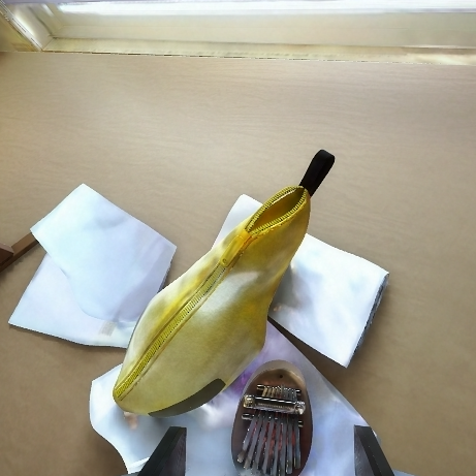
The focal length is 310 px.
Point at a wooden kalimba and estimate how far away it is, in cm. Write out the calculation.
Location: (260, 433)
Endpoints: (233, 424), (312, 424)
Apparent span = 312 − 233 = 79 px
Actual span ≈ 5.2 cm
Distance = focal length × actual span ÷ apparent span = 310 × 5.2 ÷ 79 = 20.4 cm
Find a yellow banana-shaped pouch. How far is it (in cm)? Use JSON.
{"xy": [225, 330], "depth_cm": 21.3}
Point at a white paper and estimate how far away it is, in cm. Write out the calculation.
Location: (93, 239)
Endpoints: (69, 340), (114, 204)
Apparent span = √((114 − 69)² + (340 − 204)²) = 143 px
Actual span ≈ 13.6 cm
Distance = focal length × actual span ÷ apparent span = 310 × 13.6 ÷ 143 = 29.5 cm
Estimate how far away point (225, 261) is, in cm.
22.3
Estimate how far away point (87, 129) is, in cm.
43.5
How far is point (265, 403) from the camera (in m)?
0.194
